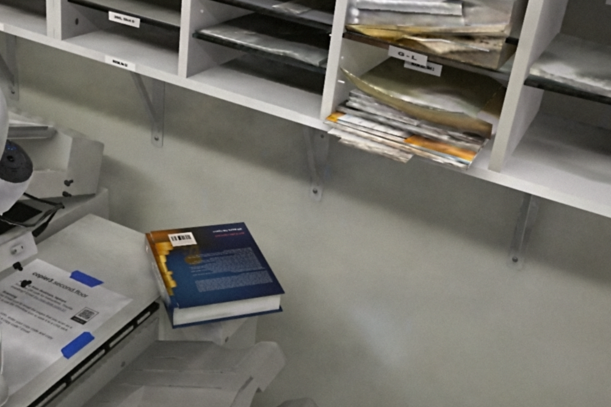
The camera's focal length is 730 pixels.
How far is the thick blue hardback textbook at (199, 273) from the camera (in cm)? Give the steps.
Physical size ≈ 19.9 cm
Edge pixels: (155, 281), (267, 263)
Size in pixels = √((267 - 155)² + (281 - 263)²) = 113 px
Depth = focal length · physical size / size in pixels = 730 · 19.9 / 113 = 128.6 cm
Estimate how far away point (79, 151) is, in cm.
144.6
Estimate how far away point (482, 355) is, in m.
1.445
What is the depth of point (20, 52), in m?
1.683
